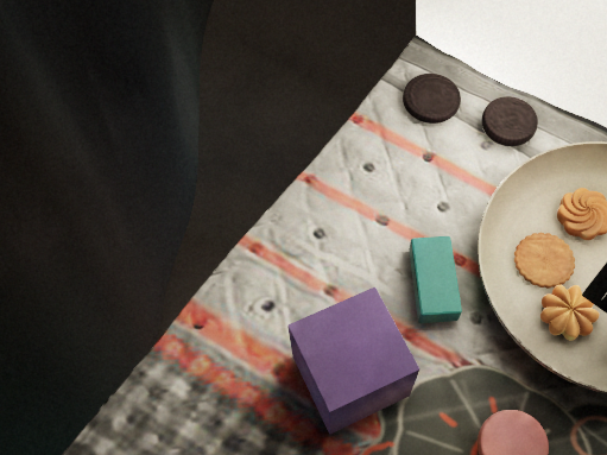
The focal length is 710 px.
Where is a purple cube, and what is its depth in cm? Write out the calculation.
Location: (367, 345)
Edge pixels: (305, 381), (401, 336)
Apparent size = √((401 − 305)² + (381 − 336)²) = 106 px
Physical size ≈ 6.9 cm
Distance from the camera = focal length × physical size ÷ apparent size = 710 × 6.9 ÷ 106 = 46.2 cm
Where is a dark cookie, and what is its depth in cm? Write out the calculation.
Location: (504, 130)
Edge pixels: (481, 121), (538, 121)
Apparent size = 538 − 481 = 57 px
Physical size ≈ 4.5 cm
Distance from the camera = focal length × physical size ÷ apparent size = 710 × 4.5 ÷ 57 = 56.1 cm
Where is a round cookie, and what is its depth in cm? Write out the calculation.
Location: (532, 253)
Edge pixels: (514, 260), (574, 260)
Apparent size = 574 − 514 = 60 px
Physical size ≈ 4.4 cm
Distance from the camera = focal length × physical size ÷ apparent size = 710 × 4.4 ÷ 60 = 52.1 cm
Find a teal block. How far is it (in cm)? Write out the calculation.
Location: (441, 265)
Edge pixels: (430, 237), (440, 321)
Apparent size = √((440 − 430)² + (321 − 237)²) = 85 px
Physical size ≈ 6.1 cm
Distance from the camera = focal length × physical size ÷ apparent size = 710 × 6.1 ÷ 85 = 51.0 cm
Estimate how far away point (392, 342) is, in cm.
42.5
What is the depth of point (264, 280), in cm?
50.4
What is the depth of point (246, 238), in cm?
51.9
